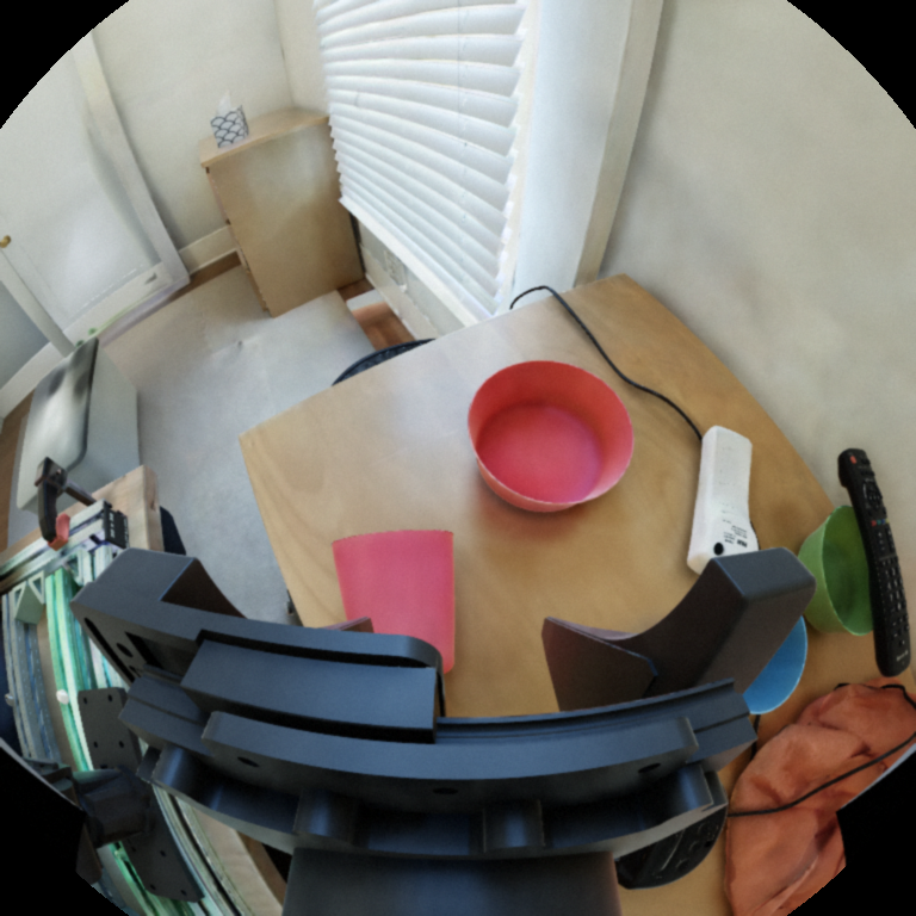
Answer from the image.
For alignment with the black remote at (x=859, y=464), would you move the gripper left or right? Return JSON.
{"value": "right"}
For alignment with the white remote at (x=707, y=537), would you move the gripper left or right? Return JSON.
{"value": "right"}
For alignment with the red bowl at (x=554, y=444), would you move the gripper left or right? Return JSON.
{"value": "right"}
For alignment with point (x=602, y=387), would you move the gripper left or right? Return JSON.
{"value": "right"}
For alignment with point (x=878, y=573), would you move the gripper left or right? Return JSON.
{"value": "right"}
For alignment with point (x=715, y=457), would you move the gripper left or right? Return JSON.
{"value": "right"}
